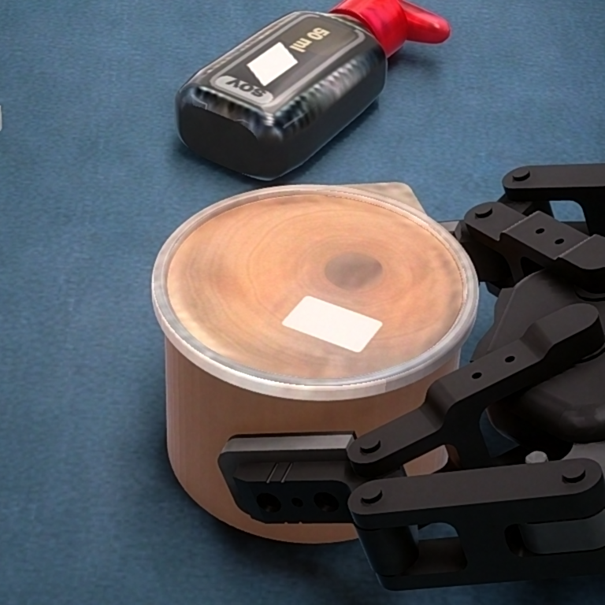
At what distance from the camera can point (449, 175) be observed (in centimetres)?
60.0

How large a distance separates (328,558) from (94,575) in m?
0.061

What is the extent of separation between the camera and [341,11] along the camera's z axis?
63.3cm

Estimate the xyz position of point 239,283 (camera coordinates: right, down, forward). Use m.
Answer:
(-0.016, -0.005, 0.457)

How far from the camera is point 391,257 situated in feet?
1.535

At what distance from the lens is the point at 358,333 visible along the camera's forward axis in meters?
0.443

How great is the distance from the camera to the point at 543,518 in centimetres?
38.7

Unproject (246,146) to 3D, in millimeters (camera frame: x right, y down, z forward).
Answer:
(-19, -51, 581)

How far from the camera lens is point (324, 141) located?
0.599 m

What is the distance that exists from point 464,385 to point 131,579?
0.103 m

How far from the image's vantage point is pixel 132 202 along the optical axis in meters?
0.582

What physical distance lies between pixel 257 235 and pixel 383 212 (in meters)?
0.036

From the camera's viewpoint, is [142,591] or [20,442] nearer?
[142,591]

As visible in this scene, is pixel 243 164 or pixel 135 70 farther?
pixel 135 70

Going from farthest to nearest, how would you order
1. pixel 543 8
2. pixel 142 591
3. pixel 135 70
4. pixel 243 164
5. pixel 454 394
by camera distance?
1. pixel 543 8
2. pixel 135 70
3. pixel 243 164
4. pixel 142 591
5. pixel 454 394

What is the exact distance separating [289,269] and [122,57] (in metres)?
0.216

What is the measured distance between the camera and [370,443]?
41.8 cm

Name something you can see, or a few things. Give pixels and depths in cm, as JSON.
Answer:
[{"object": "black bottle", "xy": [272, 96], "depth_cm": 58.4}]
